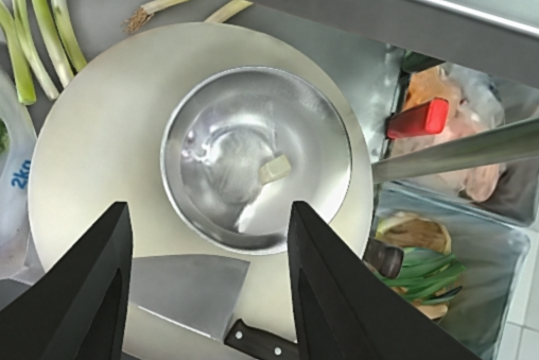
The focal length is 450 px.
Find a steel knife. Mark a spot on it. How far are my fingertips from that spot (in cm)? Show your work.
Where the fingertips would meet: pixel (210, 220), depth ≈ 10.7 cm
Steel knife: pixel (193, 292), depth ≈ 45.6 cm
Ahead = object depth - fingertip depth = 45.6 - 10.7 = 34.9 cm
Right of the fingertips ≈ -1.8 cm
Down from the fingertips ≈ 12.3 cm
Straight-line distance = sqrt(ahead^2 + right^2 + down^2) = sqrt(34.9^2 + (-1.8)^2 + 12.3^2) = 37.0 cm
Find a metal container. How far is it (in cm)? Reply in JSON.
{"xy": [194, 142], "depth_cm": 47.2}
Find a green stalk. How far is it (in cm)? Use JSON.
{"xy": [23, 82], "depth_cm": 56.5}
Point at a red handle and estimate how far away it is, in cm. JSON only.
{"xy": [409, 120], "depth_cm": 52.4}
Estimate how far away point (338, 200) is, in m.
0.403
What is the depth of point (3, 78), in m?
0.564
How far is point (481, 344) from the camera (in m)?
0.803
